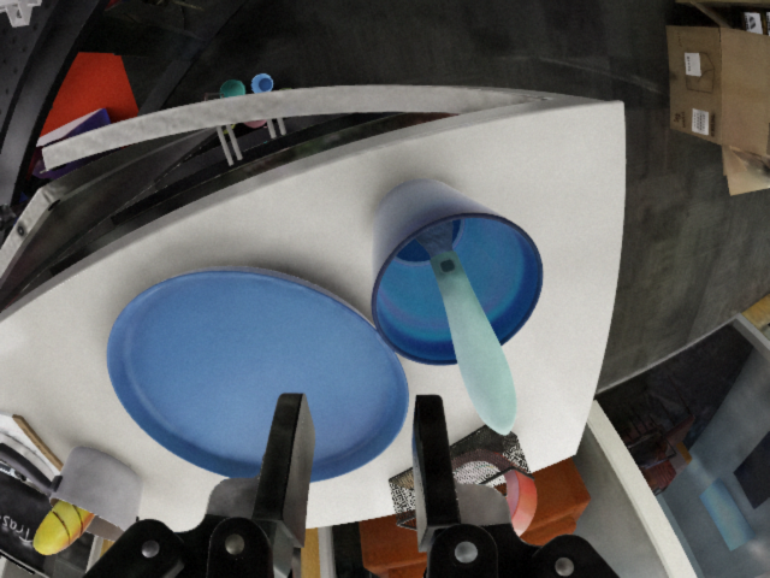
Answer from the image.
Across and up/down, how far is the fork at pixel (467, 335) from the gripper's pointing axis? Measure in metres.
0.045m to the right and 0.021m down

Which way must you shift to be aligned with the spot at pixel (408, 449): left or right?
right

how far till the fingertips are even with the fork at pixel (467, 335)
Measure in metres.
0.061m

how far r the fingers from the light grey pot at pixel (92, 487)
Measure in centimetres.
40.7cm

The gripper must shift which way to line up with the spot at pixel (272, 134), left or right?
left

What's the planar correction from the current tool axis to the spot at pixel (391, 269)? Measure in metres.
0.011m to the right and 0.018m down

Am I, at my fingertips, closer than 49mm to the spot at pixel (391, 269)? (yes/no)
no

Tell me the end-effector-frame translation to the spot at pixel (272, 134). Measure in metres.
0.086m to the left, 0.051m up and 0.230m forward

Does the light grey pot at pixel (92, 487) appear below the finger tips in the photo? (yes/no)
yes

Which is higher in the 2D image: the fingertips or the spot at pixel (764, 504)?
the fingertips

